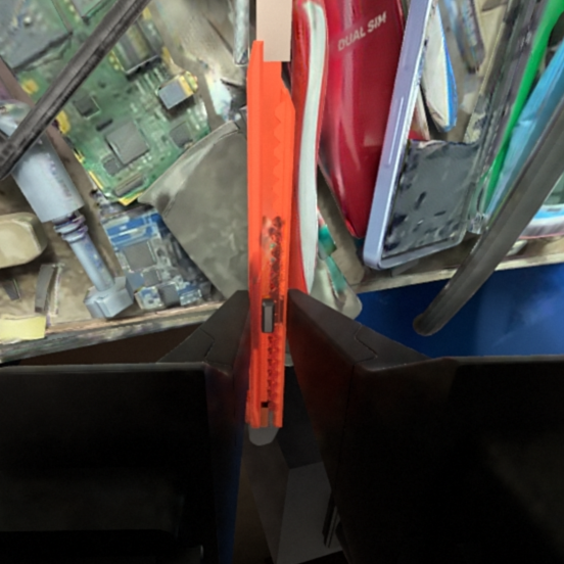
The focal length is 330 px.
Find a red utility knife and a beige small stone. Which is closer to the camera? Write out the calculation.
Red utility knife: pixel (269, 178), depth ≈ 9.0 cm
Beige small stone: pixel (29, 236), depth ≈ 12.0 cm
Comparison: 9.0 < 12.0
Closer: red utility knife
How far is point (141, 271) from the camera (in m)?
0.144
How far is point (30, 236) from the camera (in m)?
0.120
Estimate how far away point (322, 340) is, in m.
0.072
